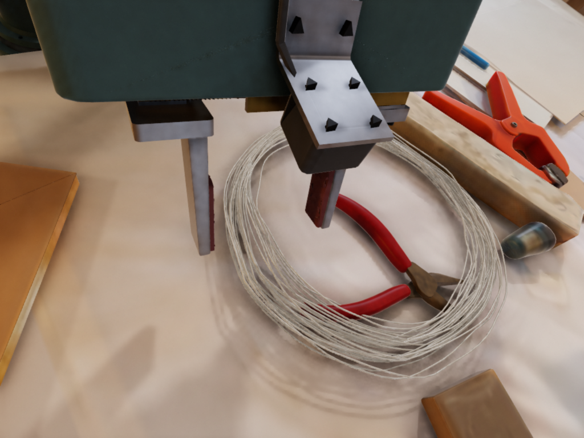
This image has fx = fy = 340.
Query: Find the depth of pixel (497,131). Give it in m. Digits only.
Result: 0.335
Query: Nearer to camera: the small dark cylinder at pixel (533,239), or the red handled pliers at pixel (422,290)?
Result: red handled pliers
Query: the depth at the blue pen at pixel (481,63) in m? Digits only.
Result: 0.428
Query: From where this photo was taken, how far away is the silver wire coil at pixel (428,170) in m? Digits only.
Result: 0.291
